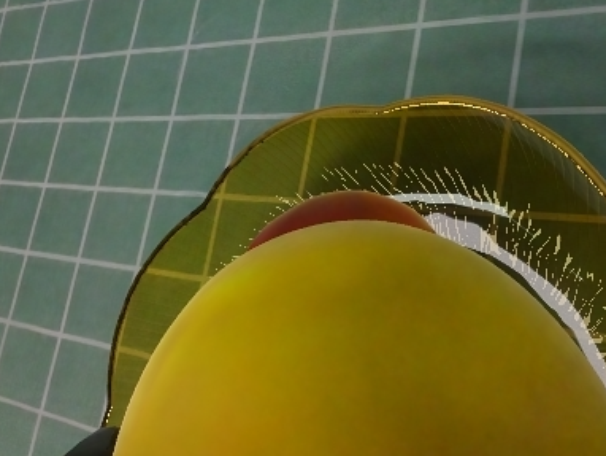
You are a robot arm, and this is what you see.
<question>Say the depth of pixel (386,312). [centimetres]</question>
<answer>8.7 centimetres</answer>
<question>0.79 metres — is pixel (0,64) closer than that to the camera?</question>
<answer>yes</answer>
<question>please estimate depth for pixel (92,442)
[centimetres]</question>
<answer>10.9 centimetres</answer>
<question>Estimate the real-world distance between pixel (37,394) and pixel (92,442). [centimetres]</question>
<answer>36.0 centimetres</answer>
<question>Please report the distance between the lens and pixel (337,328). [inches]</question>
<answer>3.4 inches</answer>
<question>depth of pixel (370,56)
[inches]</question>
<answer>14.1 inches</answer>
